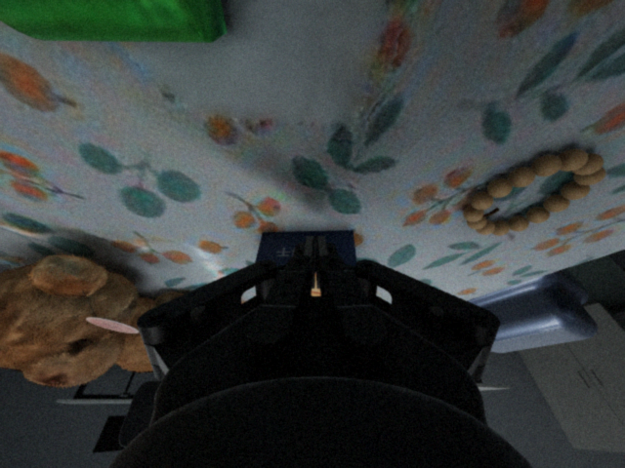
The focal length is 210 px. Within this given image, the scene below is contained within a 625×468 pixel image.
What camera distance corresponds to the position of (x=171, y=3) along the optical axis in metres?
0.065

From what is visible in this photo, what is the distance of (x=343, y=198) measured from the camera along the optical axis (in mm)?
177

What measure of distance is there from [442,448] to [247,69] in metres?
0.145

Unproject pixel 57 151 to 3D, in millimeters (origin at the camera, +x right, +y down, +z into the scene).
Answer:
(-170, -55, 141)

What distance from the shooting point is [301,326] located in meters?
0.071

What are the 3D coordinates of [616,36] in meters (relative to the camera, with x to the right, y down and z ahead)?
(0.146, -0.095, 0.102)

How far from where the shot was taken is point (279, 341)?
0.055 meters

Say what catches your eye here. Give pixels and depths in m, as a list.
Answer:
- wooden bead bracelet (582,166): 0.141 m

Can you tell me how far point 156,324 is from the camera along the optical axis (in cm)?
7.1

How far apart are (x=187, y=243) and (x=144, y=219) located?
42 millimetres

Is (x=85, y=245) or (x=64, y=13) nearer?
(x=64, y=13)

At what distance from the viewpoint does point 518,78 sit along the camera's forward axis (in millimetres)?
114

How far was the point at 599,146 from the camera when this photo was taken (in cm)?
14.5

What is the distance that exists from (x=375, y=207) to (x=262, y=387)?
0.175 metres

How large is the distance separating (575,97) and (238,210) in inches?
9.12

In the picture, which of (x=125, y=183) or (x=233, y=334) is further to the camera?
(x=125, y=183)

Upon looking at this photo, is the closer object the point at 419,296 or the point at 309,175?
the point at 419,296

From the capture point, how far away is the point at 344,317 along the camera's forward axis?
6.2 centimetres
